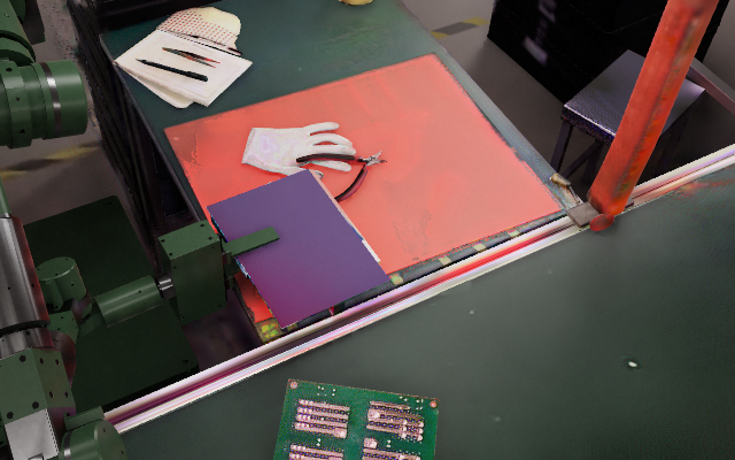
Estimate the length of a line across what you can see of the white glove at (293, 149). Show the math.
Real size ≈ 18.0 cm
Edge pixels: (243, 153), (352, 145)
Apparent size = √((352 - 243)² + (153 - 145)²) = 109 px
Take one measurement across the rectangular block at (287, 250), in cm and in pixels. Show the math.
Real size ≈ 17.8 cm
Edge pixels: (245, 278), (345, 213)
Apparent size = √((345 - 245)² + (278 - 213)²) = 119 px
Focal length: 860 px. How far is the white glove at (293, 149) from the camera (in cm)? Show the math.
Depth = focal length · real size / apparent size = 860 · 18.0 / 109 = 142.0 cm
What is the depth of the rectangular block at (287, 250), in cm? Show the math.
Depth = focal length · real size / apparent size = 860 · 17.8 / 119 = 128.6 cm
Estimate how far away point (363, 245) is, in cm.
122.8
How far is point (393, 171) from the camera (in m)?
1.405
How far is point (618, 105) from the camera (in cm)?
196.1
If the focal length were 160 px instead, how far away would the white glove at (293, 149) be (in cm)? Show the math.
Depth = focal length · real size / apparent size = 160 · 18.0 / 109 = 26.4 cm
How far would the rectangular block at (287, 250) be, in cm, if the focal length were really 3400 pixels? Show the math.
Depth = focal length · real size / apparent size = 3400 · 17.8 / 119 = 508.6 cm
